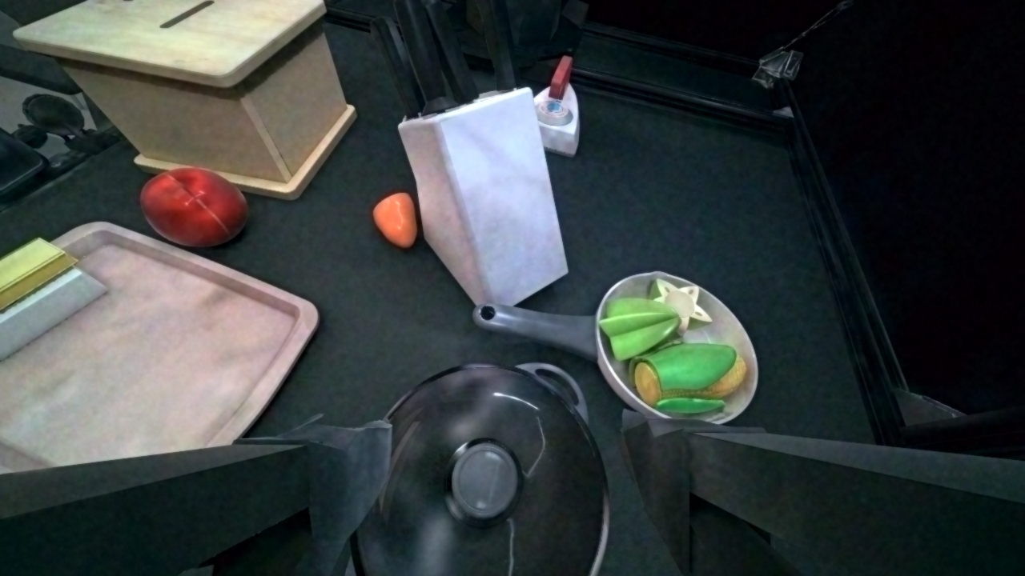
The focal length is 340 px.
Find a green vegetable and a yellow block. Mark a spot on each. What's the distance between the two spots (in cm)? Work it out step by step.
Green vegetable: at (692, 371), depth ≈ 21.3 cm
Yellow block: at (15, 281), depth ≈ 21.0 cm
Gap in the image plane ≈ 42.9 cm
Depth gap = 21.3 - 21.0 = 0.3 cm
Total distance = √(gap in the image plane² + depth gap²) = √(42.9² + 0.3²) = 42.9 cm
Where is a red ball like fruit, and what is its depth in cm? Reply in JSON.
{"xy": [232, 214], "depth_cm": 26.0}
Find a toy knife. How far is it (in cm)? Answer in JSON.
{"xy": [382, 33], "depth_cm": 19.5}
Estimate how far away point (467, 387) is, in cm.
17.0
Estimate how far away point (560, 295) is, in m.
0.291
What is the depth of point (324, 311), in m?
0.260
